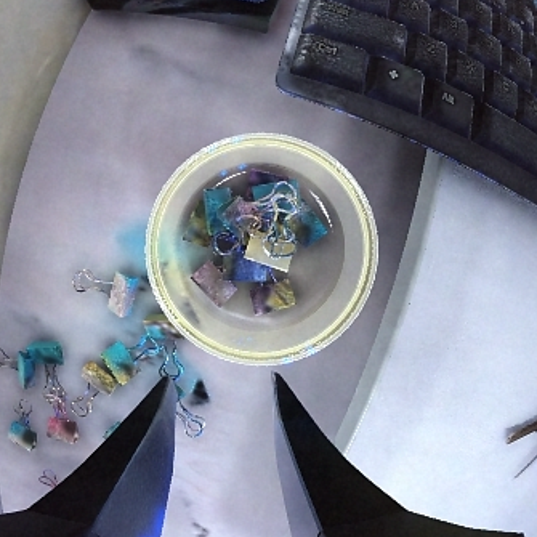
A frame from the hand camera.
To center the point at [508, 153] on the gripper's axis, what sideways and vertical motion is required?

About 11.6 centimetres right and 7.5 centimetres up.

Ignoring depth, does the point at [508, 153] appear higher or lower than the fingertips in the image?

The point at [508, 153] is higher in the image.

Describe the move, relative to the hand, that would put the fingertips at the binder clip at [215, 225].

Shift 0.7 centimetres left, 2.4 centimetres up and 8.7 centimetres forward.

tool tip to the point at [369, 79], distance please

About 12.0 centimetres straight-line.

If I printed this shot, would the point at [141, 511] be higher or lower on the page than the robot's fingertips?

The point at [141, 511] is lower in the shot.

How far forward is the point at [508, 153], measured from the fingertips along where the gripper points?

About 3.8 centimetres along the axis.

